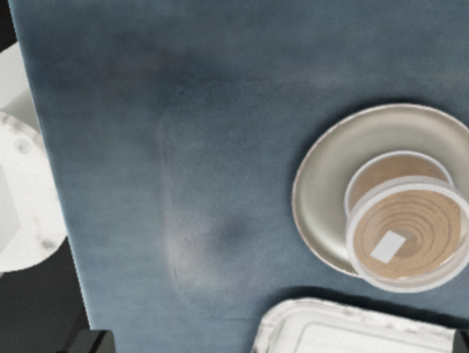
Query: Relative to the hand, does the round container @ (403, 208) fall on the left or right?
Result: Right.
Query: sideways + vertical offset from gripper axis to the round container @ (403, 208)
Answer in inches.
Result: 2.7 in right / 1.7 in down.
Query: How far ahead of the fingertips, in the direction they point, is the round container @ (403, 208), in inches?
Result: 7.6 in.
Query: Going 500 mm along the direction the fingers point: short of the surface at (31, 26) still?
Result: No.
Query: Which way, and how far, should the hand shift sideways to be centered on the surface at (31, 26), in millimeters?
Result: 156 mm left.
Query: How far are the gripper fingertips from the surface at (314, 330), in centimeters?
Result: 32.1 cm.
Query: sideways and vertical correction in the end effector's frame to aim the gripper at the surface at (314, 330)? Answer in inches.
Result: 0.7 in right / 7.0 in down.
